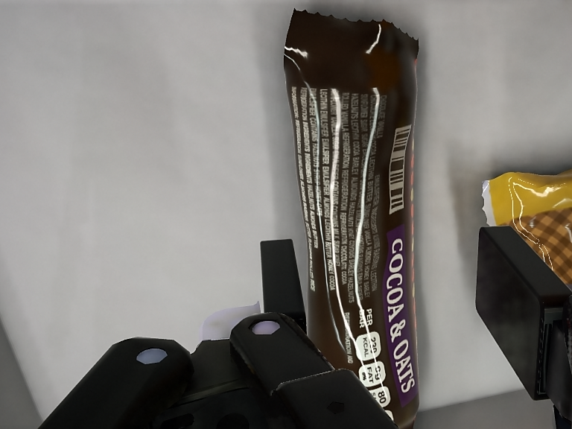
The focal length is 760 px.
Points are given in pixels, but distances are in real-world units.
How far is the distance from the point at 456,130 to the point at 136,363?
0.13 meters

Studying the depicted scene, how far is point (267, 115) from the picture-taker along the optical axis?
0.21 meters

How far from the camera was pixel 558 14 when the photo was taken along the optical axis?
8.21 inches

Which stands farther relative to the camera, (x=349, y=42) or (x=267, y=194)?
(x=267, y=194)

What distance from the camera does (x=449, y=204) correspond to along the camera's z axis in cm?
22.6

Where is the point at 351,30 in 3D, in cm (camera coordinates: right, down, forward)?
(1.6, -4.6, 18.9)

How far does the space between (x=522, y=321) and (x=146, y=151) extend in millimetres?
118

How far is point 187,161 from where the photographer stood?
218 millimetres

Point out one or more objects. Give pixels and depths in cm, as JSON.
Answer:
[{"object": "dark wrapped snack bar", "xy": [339, 170], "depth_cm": 19.7}]

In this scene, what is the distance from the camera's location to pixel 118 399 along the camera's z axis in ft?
0.35

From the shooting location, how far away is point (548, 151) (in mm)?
222

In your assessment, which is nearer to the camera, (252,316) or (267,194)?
(252,316)

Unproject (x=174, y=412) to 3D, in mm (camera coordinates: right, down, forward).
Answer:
(-17, 30, 115)

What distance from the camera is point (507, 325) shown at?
0.15 meters

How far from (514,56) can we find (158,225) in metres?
0.11

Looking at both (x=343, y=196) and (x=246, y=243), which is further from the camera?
(x=246, y=243)

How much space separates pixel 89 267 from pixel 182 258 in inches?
1.11

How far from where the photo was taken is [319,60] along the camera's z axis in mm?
190
